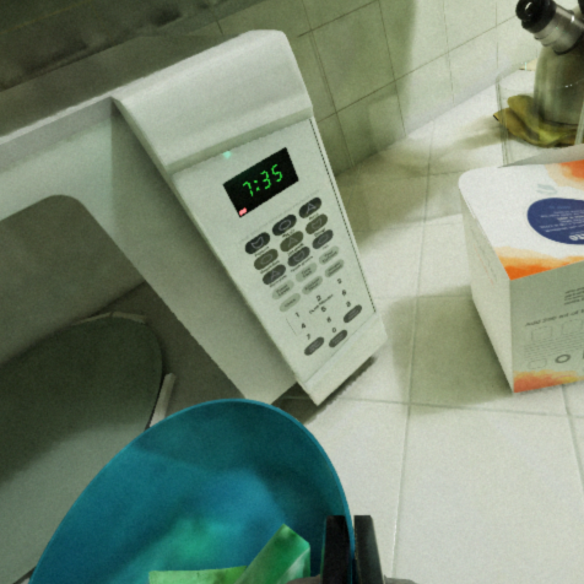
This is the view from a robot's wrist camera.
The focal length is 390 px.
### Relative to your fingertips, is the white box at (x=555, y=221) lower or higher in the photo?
Higher.

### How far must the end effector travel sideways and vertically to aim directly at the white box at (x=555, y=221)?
Right: 13 cm, up: 13 cm.

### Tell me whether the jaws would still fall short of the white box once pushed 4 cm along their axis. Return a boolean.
True

